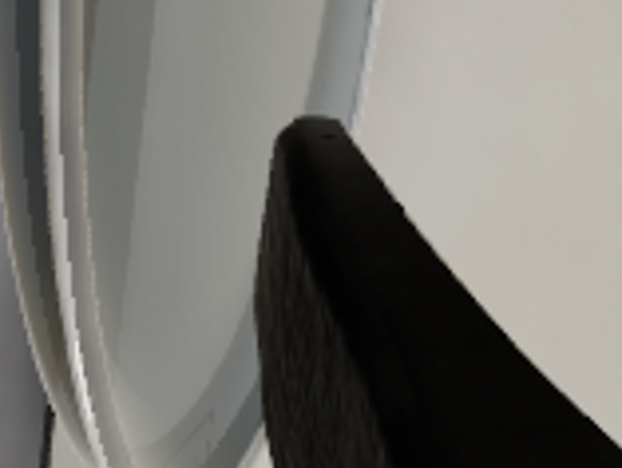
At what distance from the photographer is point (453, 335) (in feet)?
0.264

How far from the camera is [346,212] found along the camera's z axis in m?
0.091

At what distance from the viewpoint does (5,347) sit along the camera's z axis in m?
0.173

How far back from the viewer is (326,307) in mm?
84

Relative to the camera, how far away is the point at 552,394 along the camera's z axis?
7.7cm

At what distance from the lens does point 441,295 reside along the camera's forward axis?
3.29 inches

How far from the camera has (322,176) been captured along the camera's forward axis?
0.095m

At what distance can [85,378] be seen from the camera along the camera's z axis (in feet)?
0.462

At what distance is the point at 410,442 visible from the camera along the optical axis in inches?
2.83
